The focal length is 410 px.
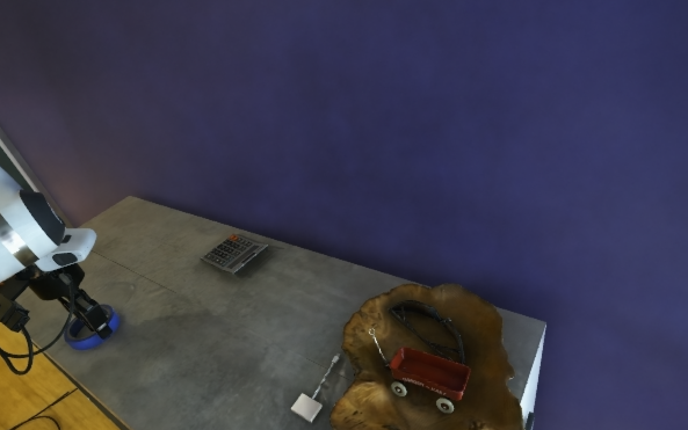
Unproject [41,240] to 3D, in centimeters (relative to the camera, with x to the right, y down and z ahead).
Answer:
(-40.4, 3.4, 53.4)

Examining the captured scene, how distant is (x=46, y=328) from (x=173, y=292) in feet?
0.878

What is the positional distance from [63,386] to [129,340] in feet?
4.171

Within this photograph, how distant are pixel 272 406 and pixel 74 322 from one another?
1.567 ft

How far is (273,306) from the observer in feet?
2.487

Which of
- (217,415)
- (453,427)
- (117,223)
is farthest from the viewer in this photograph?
(117,223)

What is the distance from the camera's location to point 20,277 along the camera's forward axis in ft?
2.032

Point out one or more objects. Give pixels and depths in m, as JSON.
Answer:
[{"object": "red toy wagon", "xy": [447, 379], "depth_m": 0.537}, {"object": "black curved eyewear", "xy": [402, 310], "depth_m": 0.630}, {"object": "grey calculator", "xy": [237, 247], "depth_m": 0.910}]

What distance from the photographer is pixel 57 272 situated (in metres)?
0.659

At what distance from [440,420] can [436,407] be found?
23 mm

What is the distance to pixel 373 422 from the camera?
51.5 centimetres

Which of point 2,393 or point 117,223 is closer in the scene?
point 117,223

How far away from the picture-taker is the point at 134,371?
695 mm

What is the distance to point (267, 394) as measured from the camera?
2.006 feet

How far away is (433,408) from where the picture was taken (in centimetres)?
53.5

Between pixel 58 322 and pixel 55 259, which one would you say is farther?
pixel 58 322

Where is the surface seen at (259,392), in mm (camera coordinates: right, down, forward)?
(-130, 273, 617)

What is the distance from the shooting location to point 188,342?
0.725 m
